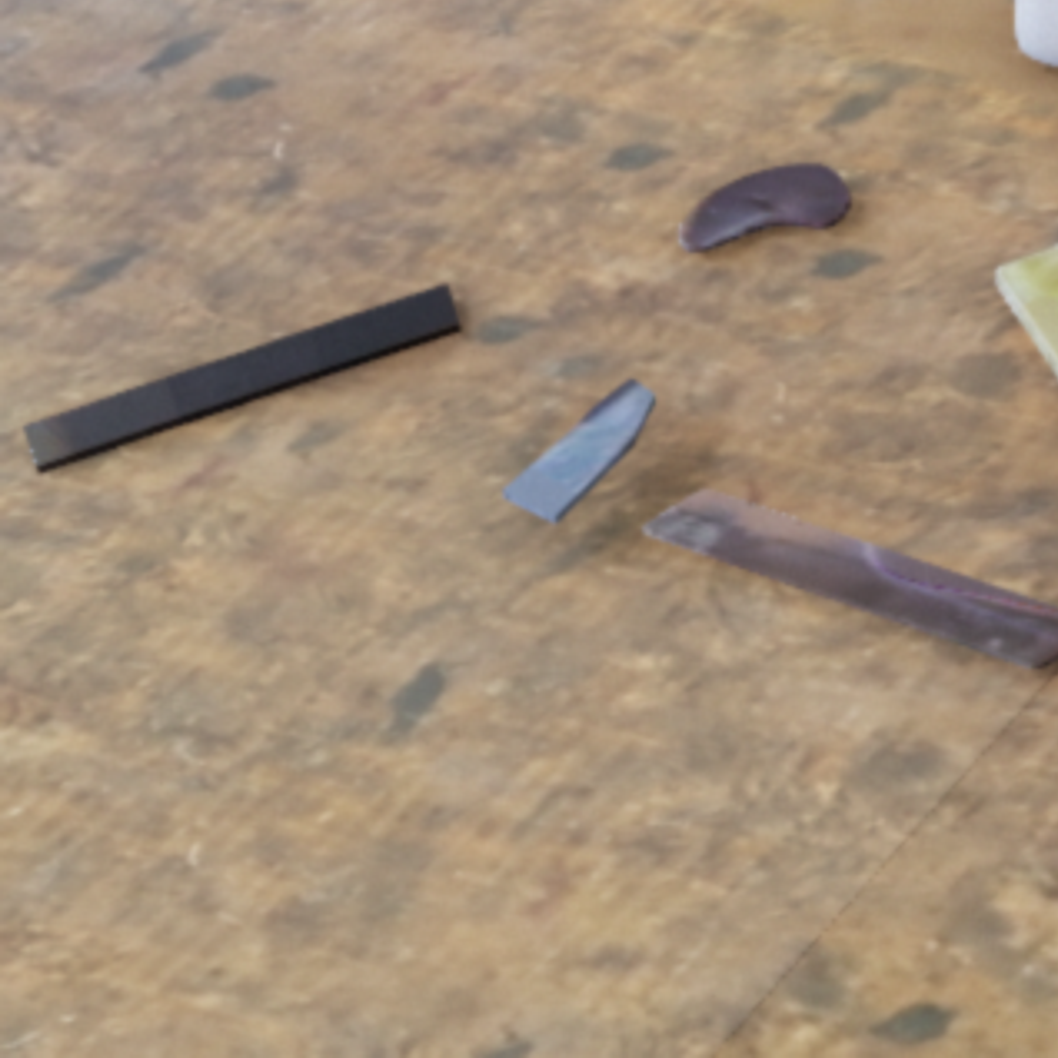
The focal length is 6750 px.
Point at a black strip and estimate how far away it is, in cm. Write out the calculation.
Position in the image: (424, 314)
Edge pixels: (30, 450), (454, 306)
Size in the image = sqrt((454 - 30)^2 + (450 - 306)^2) = 448 px
True size: about 8.0 cm
Distance = focal length * true size / size in the image = 6750 * 8.0 / 448 = 120.5 cm
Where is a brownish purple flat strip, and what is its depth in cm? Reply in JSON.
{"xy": [730, 527], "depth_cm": 115.8}
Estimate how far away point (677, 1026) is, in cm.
104.9
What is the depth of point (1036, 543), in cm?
114.3
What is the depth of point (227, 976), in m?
1.078
